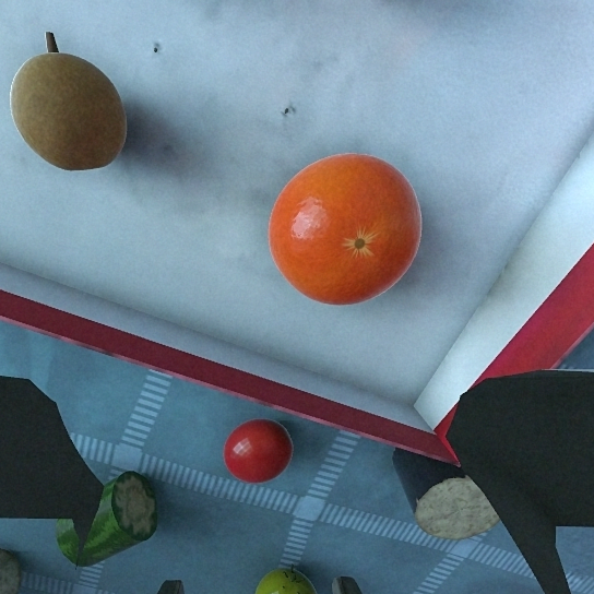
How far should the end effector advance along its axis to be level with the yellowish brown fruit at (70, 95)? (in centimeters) The yellowish brown fruit at (70, 95): 3.6 cm.
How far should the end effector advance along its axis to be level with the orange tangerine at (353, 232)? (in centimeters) The orange tangerine at (353, 232): 2.8 cm.
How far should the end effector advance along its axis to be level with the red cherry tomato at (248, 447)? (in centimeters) The red cherry tomato at (248, 447): 4.8 cm.
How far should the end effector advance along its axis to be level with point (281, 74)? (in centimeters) Point (281, 74): 6.5 cm.
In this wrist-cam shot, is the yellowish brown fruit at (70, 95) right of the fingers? no
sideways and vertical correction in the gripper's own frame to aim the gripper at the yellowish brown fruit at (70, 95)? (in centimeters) You'd move 4.5 cm left and 12.2 cm up.
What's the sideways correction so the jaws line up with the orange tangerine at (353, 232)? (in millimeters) 24 mm right.
